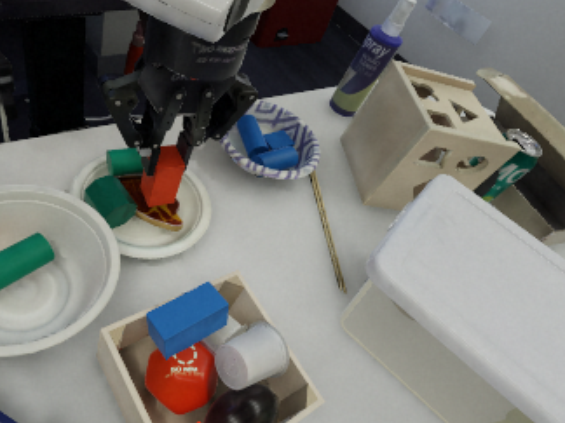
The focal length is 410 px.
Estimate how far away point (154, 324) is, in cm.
31.5
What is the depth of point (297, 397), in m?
0.340
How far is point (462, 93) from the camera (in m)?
0.580
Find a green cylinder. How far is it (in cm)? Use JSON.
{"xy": [11, 260], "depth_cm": 34.4}
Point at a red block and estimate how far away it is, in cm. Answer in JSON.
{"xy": [166, 183], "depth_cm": 40.5}
